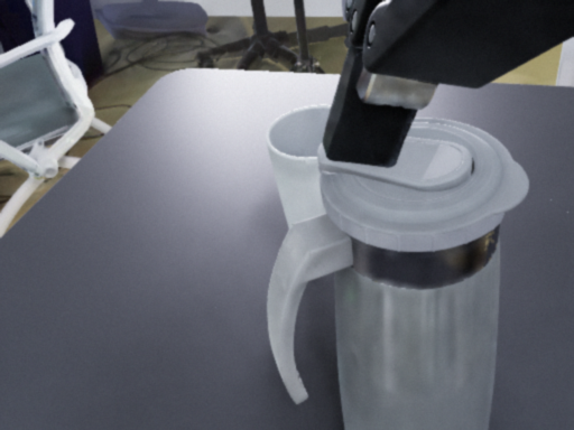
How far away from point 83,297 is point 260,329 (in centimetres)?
18.3

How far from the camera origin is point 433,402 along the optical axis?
12.33 inches

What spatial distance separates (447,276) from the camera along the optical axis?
26.1 cm

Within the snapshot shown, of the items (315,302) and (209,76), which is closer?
(315,302)

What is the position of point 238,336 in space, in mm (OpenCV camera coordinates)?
(-42, 104, 508)

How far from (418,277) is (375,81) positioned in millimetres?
137

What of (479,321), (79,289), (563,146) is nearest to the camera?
(479,321)

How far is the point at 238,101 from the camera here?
81.9 centimetres

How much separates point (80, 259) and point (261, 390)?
0.260 meters

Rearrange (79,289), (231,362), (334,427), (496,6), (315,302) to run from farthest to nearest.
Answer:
1. (79,289)
2. (315,302)
3. (231,362)
4. (334,427)
5. (496,6)

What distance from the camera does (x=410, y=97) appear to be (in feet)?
0.485

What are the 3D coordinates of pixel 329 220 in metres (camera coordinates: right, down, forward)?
(0.020, 0.002, 0.279)

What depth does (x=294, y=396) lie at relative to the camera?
32.7 cm

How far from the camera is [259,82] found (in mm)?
852

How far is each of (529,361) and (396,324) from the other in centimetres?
22.3

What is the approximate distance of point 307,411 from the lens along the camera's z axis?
445 millimetres

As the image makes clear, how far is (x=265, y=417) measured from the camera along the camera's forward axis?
1.464 ft

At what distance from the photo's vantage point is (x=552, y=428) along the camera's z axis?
16.13 inches

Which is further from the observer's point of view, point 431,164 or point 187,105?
point 187,105

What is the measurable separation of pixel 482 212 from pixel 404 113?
0.094 metres

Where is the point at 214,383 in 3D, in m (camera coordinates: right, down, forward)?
(-0.058, 0.135, 0.475)

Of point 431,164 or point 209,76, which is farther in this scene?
point 209,76

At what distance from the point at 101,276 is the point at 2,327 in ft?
0.324
